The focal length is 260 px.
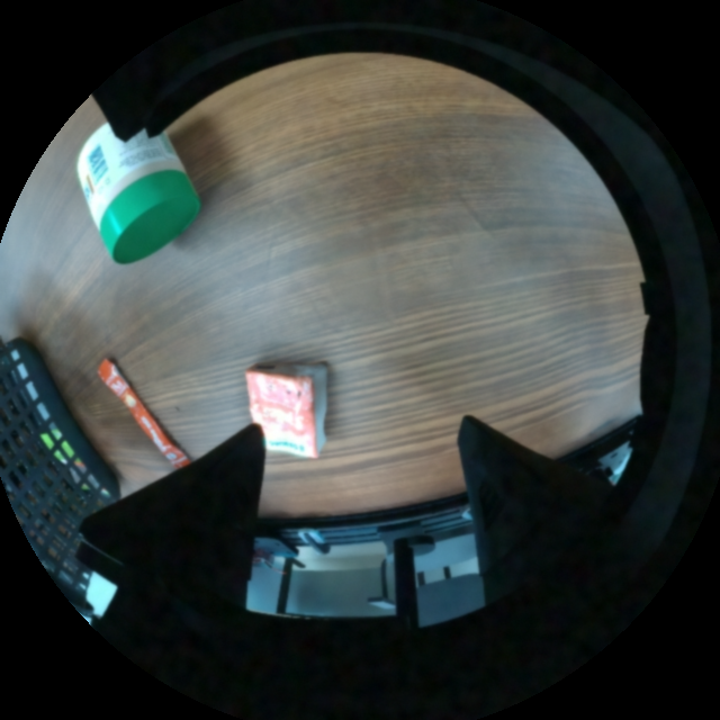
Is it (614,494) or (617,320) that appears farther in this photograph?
(617,320)

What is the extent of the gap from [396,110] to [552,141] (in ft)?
0.381

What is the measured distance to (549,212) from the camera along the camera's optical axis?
129 millimetres

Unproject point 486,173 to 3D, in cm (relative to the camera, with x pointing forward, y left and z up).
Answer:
(12.2, -8.0, 11.8)

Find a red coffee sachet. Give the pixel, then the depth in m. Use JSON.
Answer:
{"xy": [110, 379], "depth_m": 0.187}

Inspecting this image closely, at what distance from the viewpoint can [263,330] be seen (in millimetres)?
174

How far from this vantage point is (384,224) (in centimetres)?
14.2

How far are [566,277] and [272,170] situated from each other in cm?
22.1

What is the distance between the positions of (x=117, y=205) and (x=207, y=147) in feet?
0.255

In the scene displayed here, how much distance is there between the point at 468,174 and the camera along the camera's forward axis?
0.406 ft

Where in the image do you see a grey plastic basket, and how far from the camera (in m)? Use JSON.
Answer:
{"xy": [74, 432], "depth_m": 0.224}

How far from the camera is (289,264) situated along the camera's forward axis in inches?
6.05

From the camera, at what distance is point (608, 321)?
0.163m

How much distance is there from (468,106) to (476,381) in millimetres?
204

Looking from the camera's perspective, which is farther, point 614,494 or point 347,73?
point 347,73

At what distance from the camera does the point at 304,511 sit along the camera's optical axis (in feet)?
0.933

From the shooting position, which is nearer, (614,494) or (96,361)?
(614,494)

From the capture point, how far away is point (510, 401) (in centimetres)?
20.2

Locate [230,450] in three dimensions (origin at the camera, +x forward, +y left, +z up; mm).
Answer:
(74, 42, -29)
